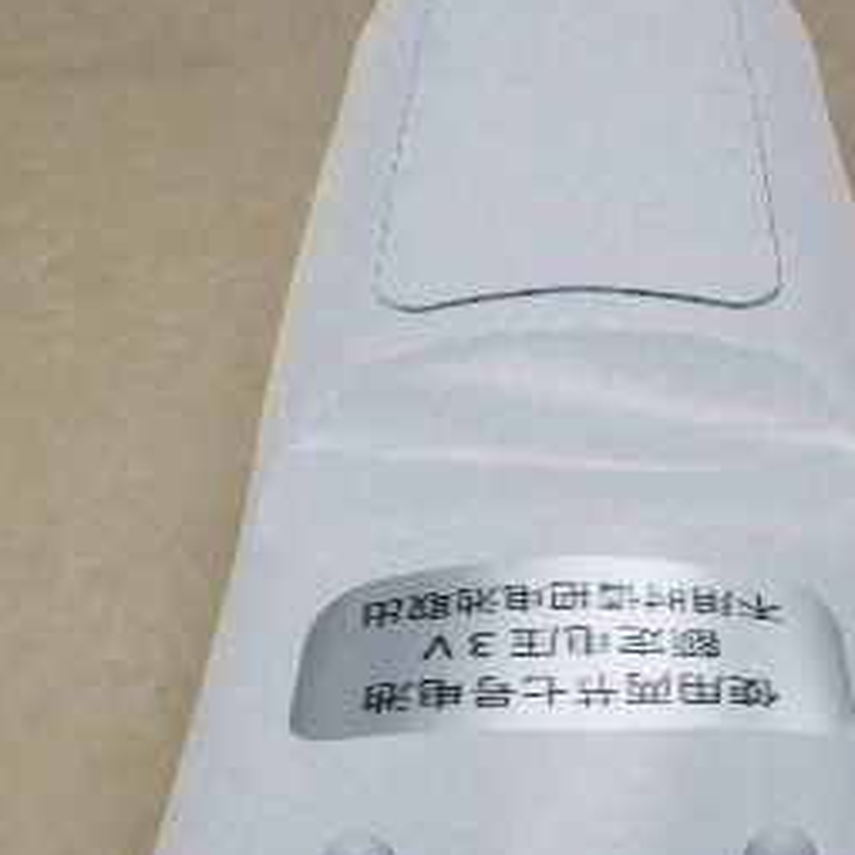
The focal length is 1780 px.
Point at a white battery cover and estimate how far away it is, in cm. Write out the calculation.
Location: (604, 119)
Endpoints: (407, 113), (753, 109)
Size in pixels = sqrt((753 - 407)^2 + (113 - 109)^2) = 346 px
Physical size: about 2.7 cm
Distance from the camera = focal length * physical size / size in pixels = 1780 * 2.7 / 346 = 13.9 cm
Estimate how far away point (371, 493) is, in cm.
10.7
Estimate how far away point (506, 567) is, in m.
0.093
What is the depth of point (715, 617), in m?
0.090
